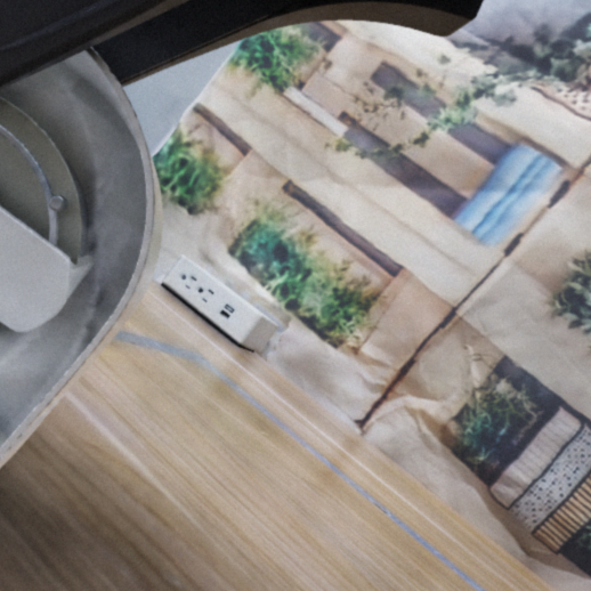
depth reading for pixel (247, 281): 31.3 inches
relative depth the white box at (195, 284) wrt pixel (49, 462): 22.0 inches
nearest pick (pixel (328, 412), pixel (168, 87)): pixel (328, 412)
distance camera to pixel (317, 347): 29.2 inches
